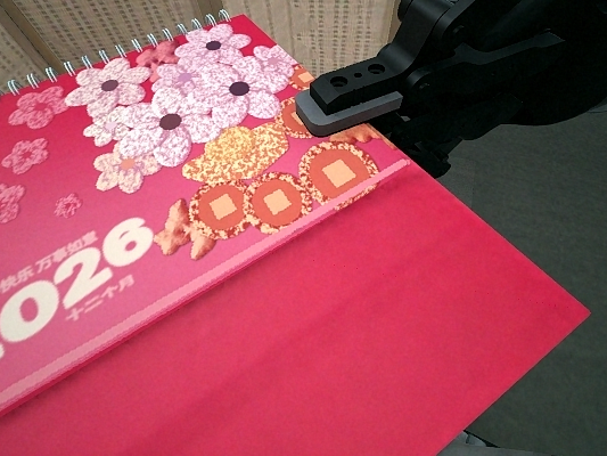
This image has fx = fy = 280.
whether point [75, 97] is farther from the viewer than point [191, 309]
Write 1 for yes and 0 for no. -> 1
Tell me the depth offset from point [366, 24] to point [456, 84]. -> -60.0 cm, approximately.
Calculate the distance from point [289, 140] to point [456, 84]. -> They're about 7.1 cm apart.
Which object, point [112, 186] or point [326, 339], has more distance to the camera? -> My answer is point [112, 186].
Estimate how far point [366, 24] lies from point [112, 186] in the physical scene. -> 82.6 cm
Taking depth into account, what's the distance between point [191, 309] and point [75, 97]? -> About 11.7 cm.
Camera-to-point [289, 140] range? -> 10.7 cm or so.
